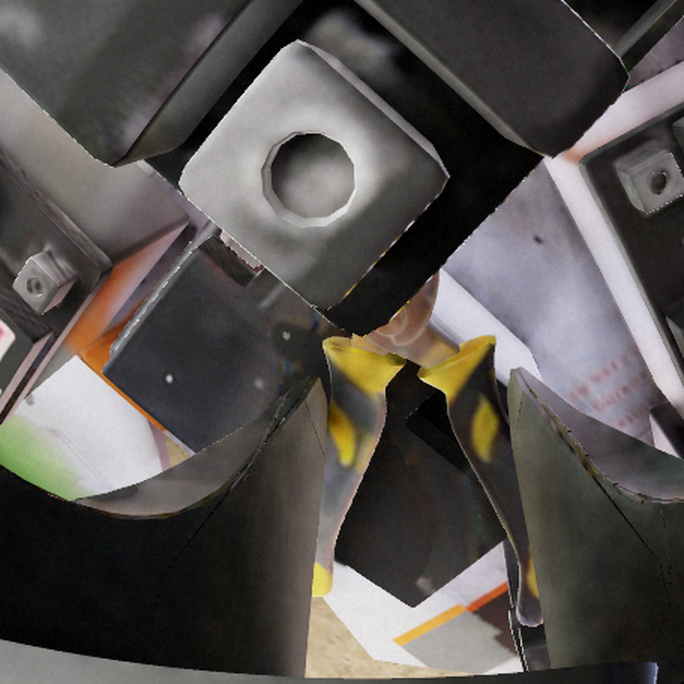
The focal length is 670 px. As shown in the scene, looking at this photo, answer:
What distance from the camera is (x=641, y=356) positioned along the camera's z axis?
240 mm

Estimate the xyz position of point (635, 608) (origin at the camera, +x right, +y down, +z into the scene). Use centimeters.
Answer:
(3.1, 3.0, 6.4)

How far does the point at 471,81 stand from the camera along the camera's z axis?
3.3 cm

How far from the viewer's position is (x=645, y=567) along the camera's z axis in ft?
0.197

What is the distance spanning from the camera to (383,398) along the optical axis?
15.1 centimetres

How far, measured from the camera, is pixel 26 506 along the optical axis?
4.3 centimetres

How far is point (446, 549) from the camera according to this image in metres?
0.175

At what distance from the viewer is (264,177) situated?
0.036 m

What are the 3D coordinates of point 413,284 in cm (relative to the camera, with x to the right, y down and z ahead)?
(0.5, -0.4, 4.9)

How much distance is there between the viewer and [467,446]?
0.150 metres

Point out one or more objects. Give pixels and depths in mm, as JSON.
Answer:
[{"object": "black battery", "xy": [47, 266], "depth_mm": 161}]

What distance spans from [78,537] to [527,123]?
4.5cm
